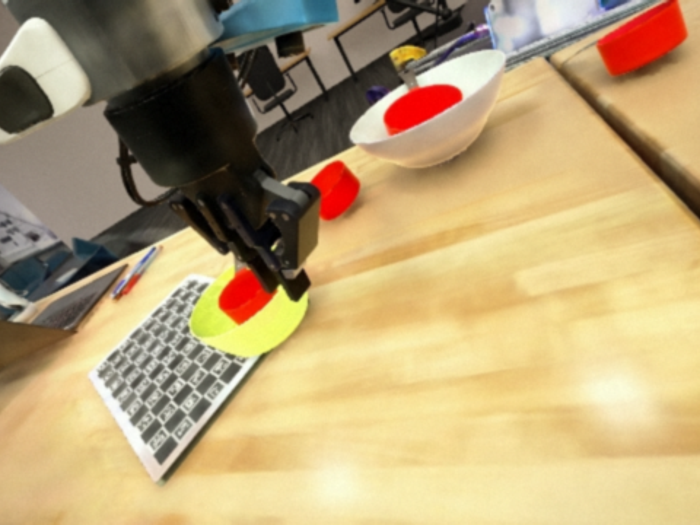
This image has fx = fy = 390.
Q: Distance between the red measuring cup seen at (x=630, y=44) and the white bowl seen at (x=483, y=75) please
Measure in cm. Answer in a sentence.
A: The distance from the red measuring cup seen at (x=630, y=44) to the white bowl seen at (x=483, y=75) is 12.8 centimetres.
Q: Which of the white bowl seen at (x=483, y=75) and the red measuring cup seen at (x=630, y=44) is at the greater distance from the camera? Answer in a sentence.
A: Seen from the camera, of the white bowl seen at (x=483, y=75) and the red measuring cup seen at (x=630, y=44) the further one is the white bowl.
Q: So how far away from us is point (x=623, y=37) in this picture, in cm? Answer in a sentence.
A: The distance between the lens and point (x=623, y=37) is 38.7 centimetres.
Q: closest to cam between point (x=38, y=308) and point (x=374, y=347)? Answer in a sentence.
A: In this photo, of point (x=38, y=308) and point (x=374, y=347), the one closer to the camera is point (x=374, y=347).
Q: point (x=194, y=21) further from lens than point (x=315, y=401)
Return a boolean.
A: false
